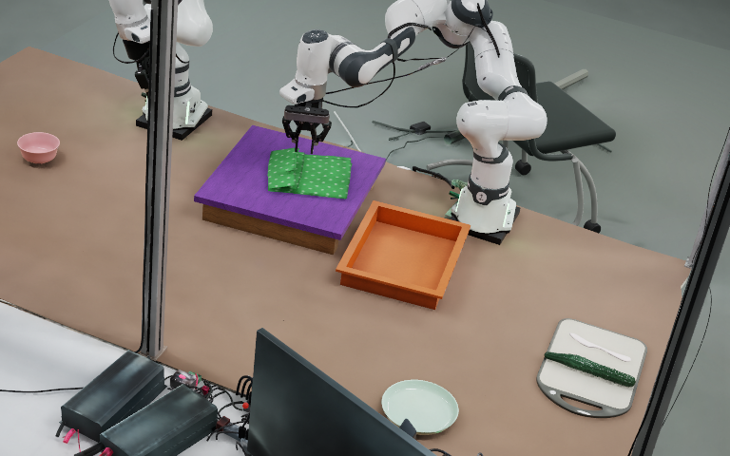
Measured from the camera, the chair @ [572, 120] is 16 ft away.
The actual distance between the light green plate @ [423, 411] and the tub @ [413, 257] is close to 2 ft.
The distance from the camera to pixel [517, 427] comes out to 9 ft.
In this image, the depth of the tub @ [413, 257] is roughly 11 ft.
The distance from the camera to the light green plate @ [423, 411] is 9 ft.
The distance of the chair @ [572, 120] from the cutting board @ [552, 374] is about 6 ft.
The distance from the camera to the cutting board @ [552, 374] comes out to 10 ft.
